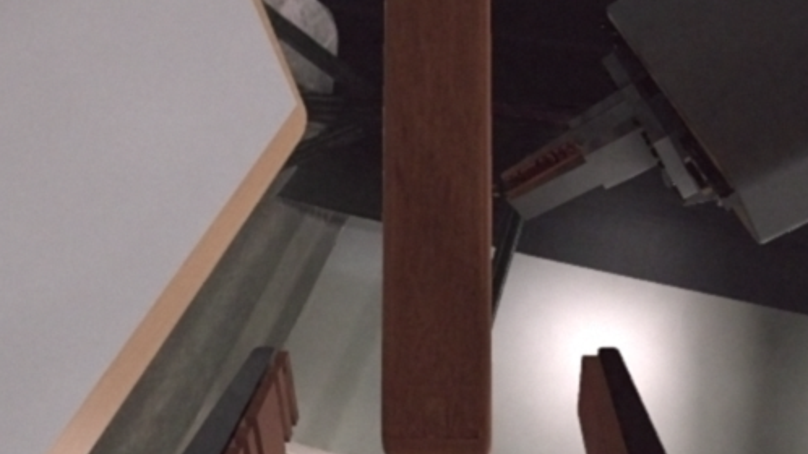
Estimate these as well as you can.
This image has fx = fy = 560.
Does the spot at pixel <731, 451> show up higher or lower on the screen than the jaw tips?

lower

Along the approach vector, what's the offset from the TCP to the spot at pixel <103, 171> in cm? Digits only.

30.8

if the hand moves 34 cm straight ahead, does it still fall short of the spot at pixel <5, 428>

no

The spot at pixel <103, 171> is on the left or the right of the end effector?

left

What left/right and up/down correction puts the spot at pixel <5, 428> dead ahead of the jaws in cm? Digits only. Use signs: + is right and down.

-31.6, 22.4

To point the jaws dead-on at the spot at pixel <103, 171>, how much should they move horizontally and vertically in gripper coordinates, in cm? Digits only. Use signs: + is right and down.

-27.4, 7.4

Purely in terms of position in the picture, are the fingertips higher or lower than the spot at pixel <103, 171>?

lower

